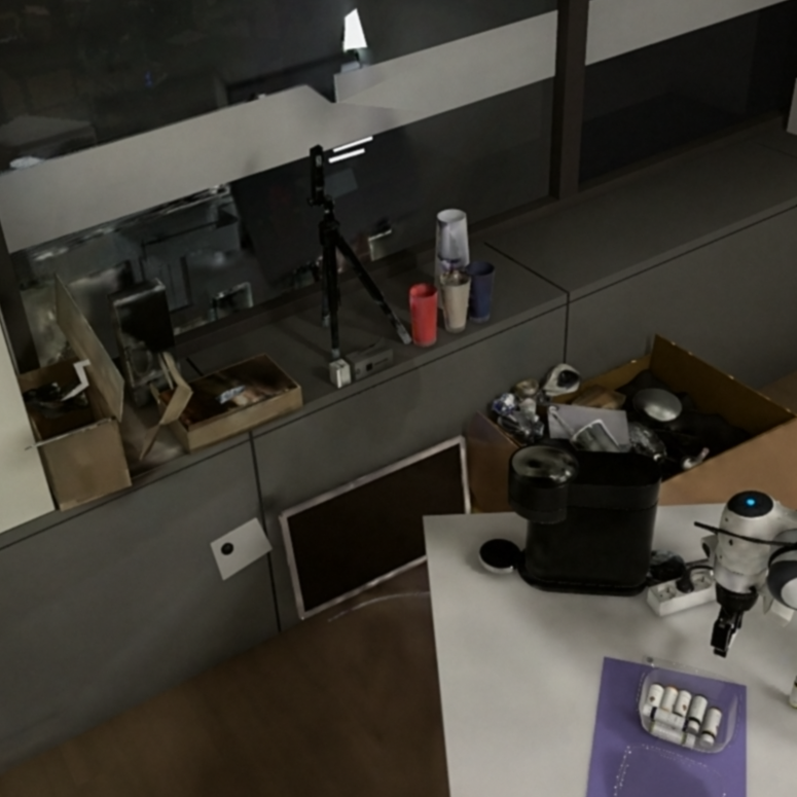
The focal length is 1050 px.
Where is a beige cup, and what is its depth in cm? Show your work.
Position in the image: (448, 281)
Opposite edges: (455, 270), (455, 333)
Size in pixels = 333 − 270 = 63 px
Physical size ≈ 17.9 cm
Depth = focal length × physical size ÷ size in pixels = 1050 × 17.9 ÷ 63 = 298.3 cm
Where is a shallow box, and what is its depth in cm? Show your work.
Position in the image: (246, 383)
Opposite edges: (169, 427), (289, 376)
Size in pixels = √((289 − 169)² + (427 − 376)²) = 130 px
Physical size ≈ 34.4 cm
Depth = focal length × physical size ÷ size in pixels = 1050 × 34.4 ÷ 130 = 277.8 cm
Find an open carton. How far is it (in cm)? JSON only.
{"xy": [86, 473], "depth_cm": 252.3}
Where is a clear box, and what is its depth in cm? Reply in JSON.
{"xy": [656, 793], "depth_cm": 182.5}
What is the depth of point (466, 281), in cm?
295.1
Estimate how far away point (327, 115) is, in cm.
296.3
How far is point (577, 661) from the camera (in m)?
2.093
